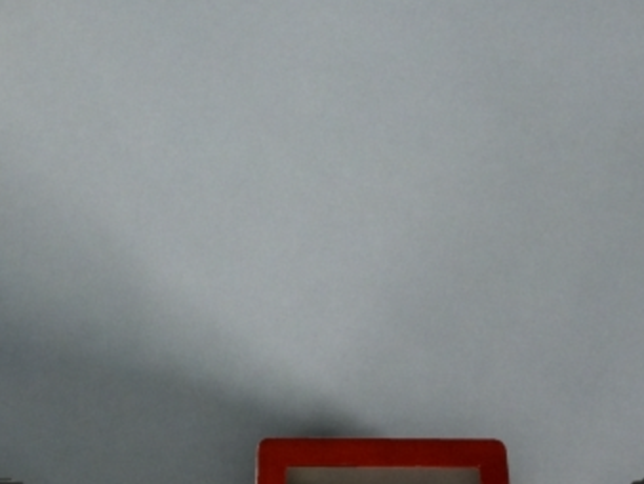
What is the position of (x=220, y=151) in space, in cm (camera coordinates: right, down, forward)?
(-1.8, -1.6, 16.8)

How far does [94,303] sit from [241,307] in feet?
0.08

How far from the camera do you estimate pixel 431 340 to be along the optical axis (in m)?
0.15

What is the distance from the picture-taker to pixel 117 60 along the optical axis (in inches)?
6.89

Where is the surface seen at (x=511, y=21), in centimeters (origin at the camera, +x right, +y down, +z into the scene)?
(3.6, -4.1, 18.0)

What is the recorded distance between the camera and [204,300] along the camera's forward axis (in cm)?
15.7

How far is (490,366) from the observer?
15.4 cm

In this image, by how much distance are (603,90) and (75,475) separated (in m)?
0.11

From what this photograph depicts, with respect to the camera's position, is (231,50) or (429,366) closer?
(429,366)

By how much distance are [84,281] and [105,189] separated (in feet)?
0.06

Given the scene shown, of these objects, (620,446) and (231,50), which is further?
(231,50)

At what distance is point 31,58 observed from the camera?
17.5cm

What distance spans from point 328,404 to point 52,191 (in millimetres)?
60

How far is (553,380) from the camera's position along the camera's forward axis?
153 millimetres

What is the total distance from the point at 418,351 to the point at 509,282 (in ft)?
0.06

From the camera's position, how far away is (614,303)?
15.8 cm

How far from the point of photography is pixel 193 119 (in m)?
0.17

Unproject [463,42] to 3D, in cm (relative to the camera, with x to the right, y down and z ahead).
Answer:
(2.6, -3.7, 17.8)

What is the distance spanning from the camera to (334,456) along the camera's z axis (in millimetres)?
117

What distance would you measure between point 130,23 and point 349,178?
0.05m

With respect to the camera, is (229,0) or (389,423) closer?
(389,423)
